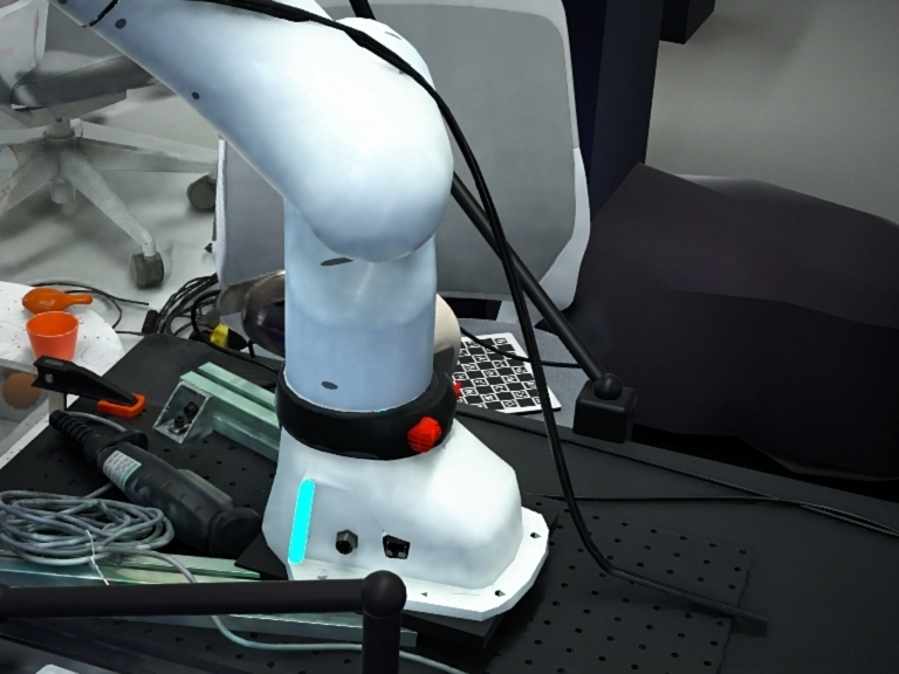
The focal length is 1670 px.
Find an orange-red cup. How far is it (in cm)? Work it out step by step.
Position in the image: (47, 339)
Edges: (28, 333), (77, 337)
Apparent size = √((77 − 28)² + (337 − 333)²) = 49 px
True size ≈ 5.3 cm
Depth = focal length × true size / apparent size = 1670 × 5.3 / 49 = 180.6 cm
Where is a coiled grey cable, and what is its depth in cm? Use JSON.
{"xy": [46, 507], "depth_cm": 133.9}
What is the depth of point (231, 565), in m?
1.27
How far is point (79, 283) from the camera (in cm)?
322.2
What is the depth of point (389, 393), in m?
1.21
